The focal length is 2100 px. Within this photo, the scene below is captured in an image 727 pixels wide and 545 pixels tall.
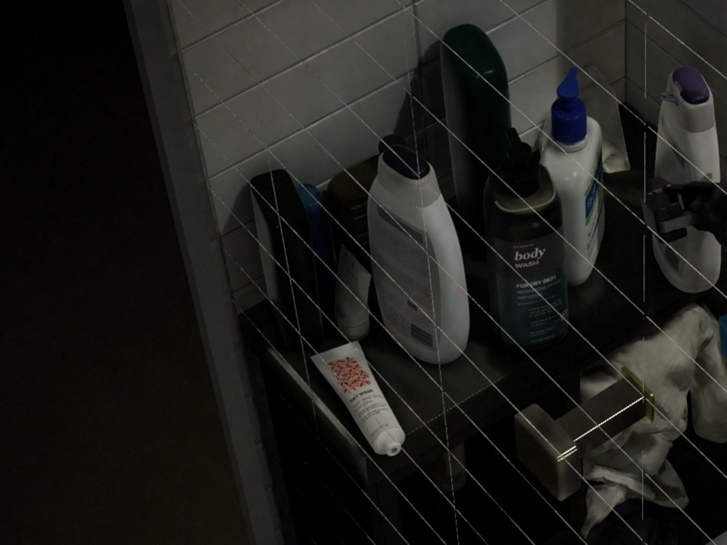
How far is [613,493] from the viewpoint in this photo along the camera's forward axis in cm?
207.9

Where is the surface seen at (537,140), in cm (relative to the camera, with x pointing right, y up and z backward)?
(16.7, 12.7, -202.3)

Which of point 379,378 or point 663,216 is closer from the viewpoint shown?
point 663,216

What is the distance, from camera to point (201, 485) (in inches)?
119.23

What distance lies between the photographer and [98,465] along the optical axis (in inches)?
120.87

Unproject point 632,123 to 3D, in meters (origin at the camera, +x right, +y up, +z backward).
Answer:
(0.262, 0.145, -2.043)

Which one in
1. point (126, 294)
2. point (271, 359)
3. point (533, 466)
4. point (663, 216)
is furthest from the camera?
point (126, 294)

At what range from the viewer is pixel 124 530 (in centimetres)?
298.8

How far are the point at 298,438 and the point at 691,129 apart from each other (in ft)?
1.622

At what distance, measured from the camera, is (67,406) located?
10.338ft

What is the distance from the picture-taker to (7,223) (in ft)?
11.218

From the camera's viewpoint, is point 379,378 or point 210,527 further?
point 210,527

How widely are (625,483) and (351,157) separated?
454 mm

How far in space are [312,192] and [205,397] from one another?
133.0 centimetres

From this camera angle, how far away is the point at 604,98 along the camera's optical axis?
199.2cm

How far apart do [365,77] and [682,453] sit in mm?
564

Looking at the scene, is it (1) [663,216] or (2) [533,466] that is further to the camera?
(1) [663,216]

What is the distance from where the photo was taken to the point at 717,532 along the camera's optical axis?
7.619ft

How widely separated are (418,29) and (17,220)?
170.9 cm

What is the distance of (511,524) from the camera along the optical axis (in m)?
2.090

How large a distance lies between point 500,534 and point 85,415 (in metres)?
1.187

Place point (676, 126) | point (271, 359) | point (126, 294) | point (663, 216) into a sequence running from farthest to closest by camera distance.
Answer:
1. point (126, 294)
2. point (271, 359)
3. point (676, 126)
4. point (663, 216)

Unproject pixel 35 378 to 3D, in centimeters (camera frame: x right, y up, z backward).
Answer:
(-49.7, -16.1, -319.3)
